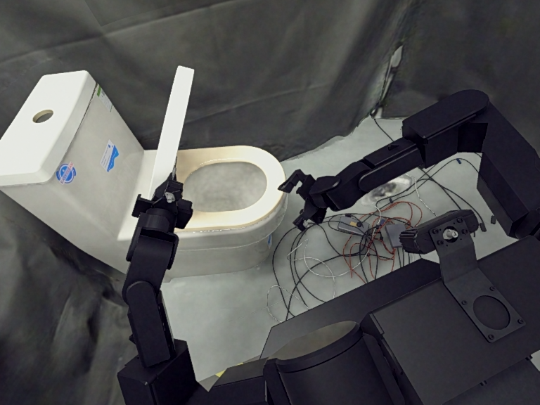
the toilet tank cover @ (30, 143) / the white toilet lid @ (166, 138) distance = 298 millimeters
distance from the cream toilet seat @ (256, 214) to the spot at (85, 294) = 638 millimeters
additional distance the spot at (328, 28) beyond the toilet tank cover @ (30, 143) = 461 millimeters
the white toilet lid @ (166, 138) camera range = 618 millimeters
